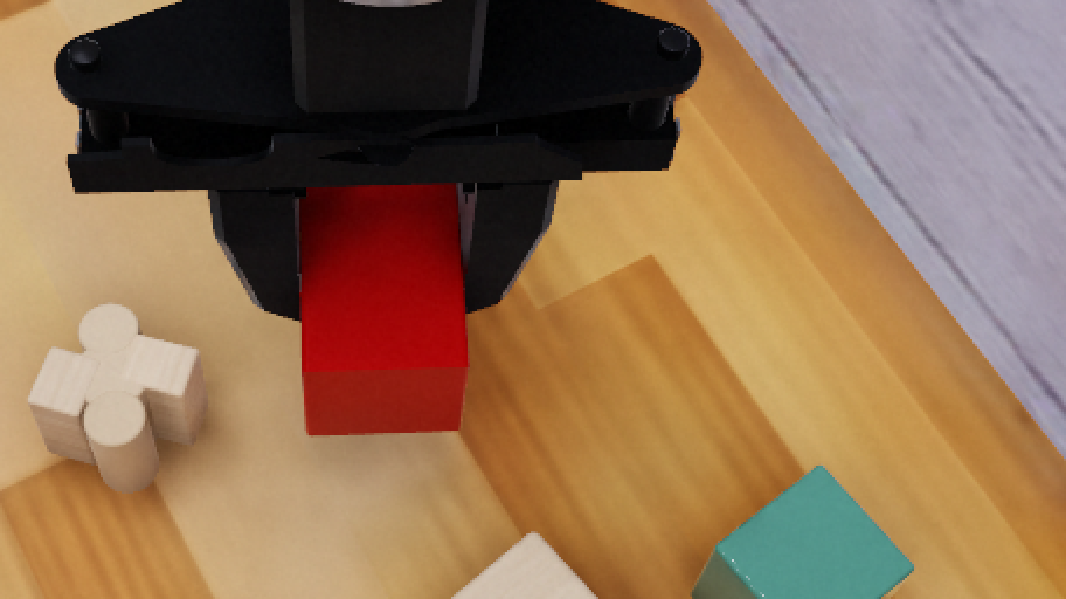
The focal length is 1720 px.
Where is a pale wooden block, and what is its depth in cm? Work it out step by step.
Pixel: (92, 403)
Opposite edges: (46, 355), (194, 442)
Span in pixels = √((194 - 46)² + (442 - 355)²) = 172 px
Real span ≈ 3.7 cm
Depth = focal length × real span / span in pixels = 1720 × 3.7 / 172 = 37.0 cm
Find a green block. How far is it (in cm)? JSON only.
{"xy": [840, 558], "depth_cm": 32.7}
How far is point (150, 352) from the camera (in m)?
0.344
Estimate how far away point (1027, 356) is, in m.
0.370
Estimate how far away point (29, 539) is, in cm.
35.1
